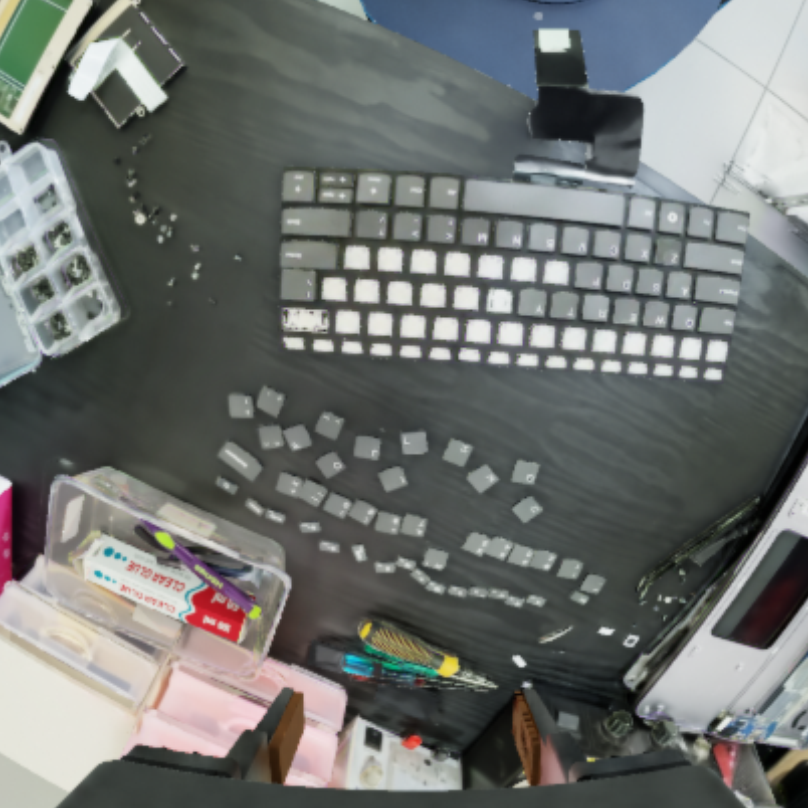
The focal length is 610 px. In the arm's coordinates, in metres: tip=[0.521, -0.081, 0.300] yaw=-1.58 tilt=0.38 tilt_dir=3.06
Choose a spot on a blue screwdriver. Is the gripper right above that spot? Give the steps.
Blue screwdriver: pixel (392, 672)
Where the gripper would land: (423, 452)
Gap right in the picture ≈ -0.020 m
Gap up in the picture ≈ -0.178 m
Picture right, in the arm's axes = (cos(yaw), sin(yaw)) = (cos(-1.58), sin(-1.58)) = (-0.009, -1.000)
Picture up, in the arm's axes = (-sin(yaw), cos(yaw)) = (1.000, -0.009)
Move = gap right * picture right + gap up * picture up = -0.020 * (-0.009, -1.000) + (-0.178) * (1.000, -0.009) = (-0.178, 0.022) m
New position = tip + move = (0.521, -0.081) + (-0.178, 0.022) = (0.343, -0.059) m
Length of the move = sqrt((-0.178)^2 + 0.022^2) = 0.179 m
Lined up (within 0.02 m)? 0.179 >= 0.02, so no
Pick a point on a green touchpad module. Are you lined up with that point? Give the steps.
Green touchpad module: pixel (35, 33)
Where the gripper would land: (423, 452)
Gap right in the picture ≈ -0.251 m
Gap up in the picture ≈ 0.279 m
Picture right, in the arm's axes = (cos(yaw), sin(yaw)) = (cos(-1.58), sin(-1.58)) = (-0.009, -1.000)
Picture up, in the arm's axes = (-sin(yaw), cos(yaw)) = (1.000, -0.009)
Move = gap right * picture right + gap up * picture up = -0.251 * (-0.009, -1.000) + 0.279 * (1.000, -0.009) = (0.281, 0.248) m
New position = tip + move = (0.521, -0.081) + (0.281, 0.248) = (0.802, 0.167) m
Length of the move = sqrt(0.281^2 + 0.248^2) = 0.375 m
Lined up (within 0.02 m)? 0.375 >= 0.02, so no
